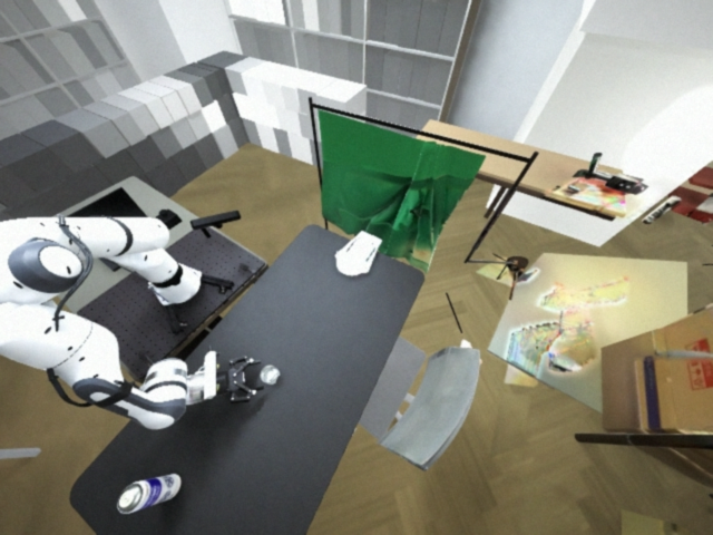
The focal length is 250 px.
Q: Which of the two, the flat whitish board located at (348, 256) or the white spray can located at (127, 498), is further from the camera?
A: The flat whitish board lies farther out.
Q: Which of the two, the spot at pixel (348, 255) or the spot at pixel (348, 383), is further from the camera?
A: The spot at pixel (348, 255) lies farther out.
Q: Which of the two, the spot at pixel (158, 329) or the spot at pixel (212, 243), is further from the camera?
A: The spot at pixel (212, 243) lies farther out.
